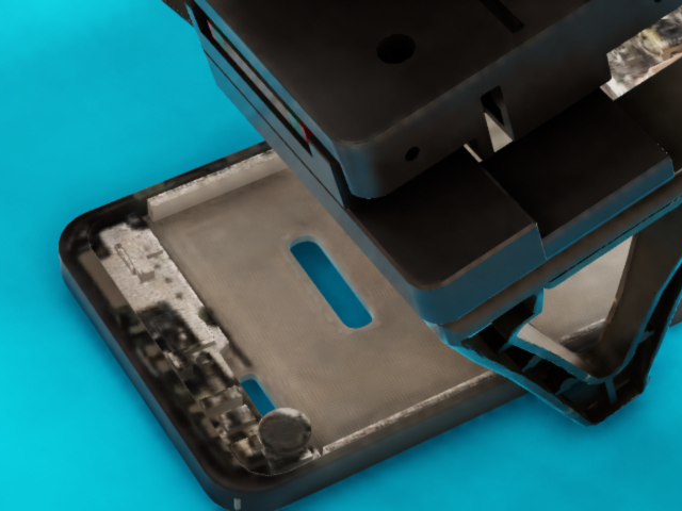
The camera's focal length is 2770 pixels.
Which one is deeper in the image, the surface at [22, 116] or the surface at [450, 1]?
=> surface at [22, 116]
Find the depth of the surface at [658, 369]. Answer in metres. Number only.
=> 0.488
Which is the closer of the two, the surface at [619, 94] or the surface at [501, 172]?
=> surface at [501, 172]
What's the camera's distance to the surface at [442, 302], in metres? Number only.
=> 0.402
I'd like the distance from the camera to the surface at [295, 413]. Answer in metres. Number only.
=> 0.471
